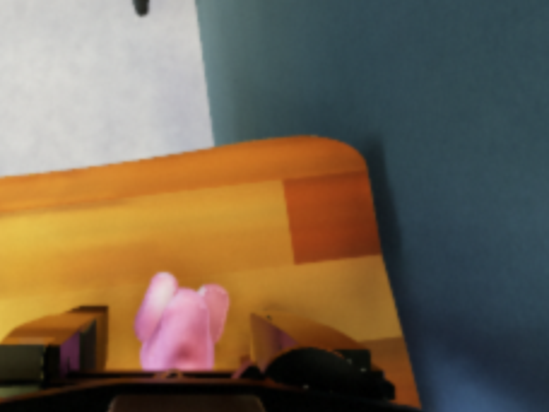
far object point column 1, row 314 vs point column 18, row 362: point column 1, row 314
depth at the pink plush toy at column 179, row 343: 135 millimetres
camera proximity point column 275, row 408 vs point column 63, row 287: point column 275, row 408
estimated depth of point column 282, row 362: 97 millimetres
